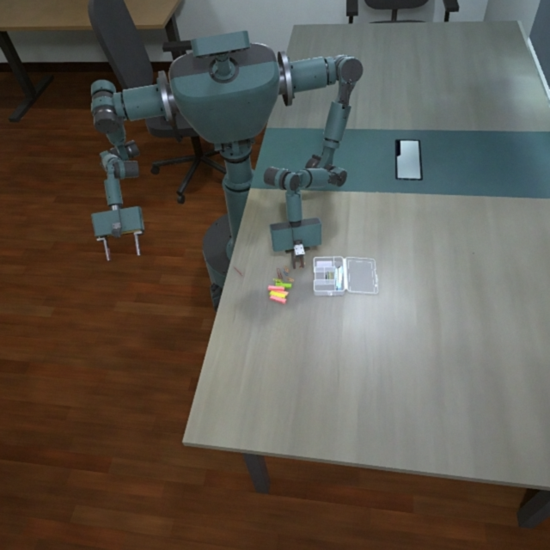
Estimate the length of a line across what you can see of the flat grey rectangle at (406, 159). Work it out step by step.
Real size ≈ 8.5 cm
Endpoints: (397, 159), (419, 159)
Apparent size = 419 - 397 = 22 px
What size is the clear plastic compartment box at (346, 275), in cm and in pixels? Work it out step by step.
Real size ≈ 19.8 cm
Endpoints: (314, 275), (377, 275)
Apparent size = 377 - 314 = 63 px
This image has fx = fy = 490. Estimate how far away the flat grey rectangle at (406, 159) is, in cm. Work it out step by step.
Depth = focal length × real size / apparent size = 490 × 8.5 / 22 = 189.3 cm
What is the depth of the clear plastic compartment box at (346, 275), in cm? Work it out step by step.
Depth = focal length × real size / apparent size = 490 × 19.8 / 63 = 154.0 cm
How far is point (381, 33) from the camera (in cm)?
262.2
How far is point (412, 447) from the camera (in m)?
1.222
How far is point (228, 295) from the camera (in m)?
1.574
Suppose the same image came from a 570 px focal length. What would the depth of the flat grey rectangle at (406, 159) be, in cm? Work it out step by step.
Depth = focal length × real size / apparent size = 570 × 8.5 / 22 = 220.2 cm
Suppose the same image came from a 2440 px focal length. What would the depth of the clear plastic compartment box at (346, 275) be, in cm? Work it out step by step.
Depth = focal length × real size / apparent size = 2440 × 19.8 / 63 = 766.9 cm
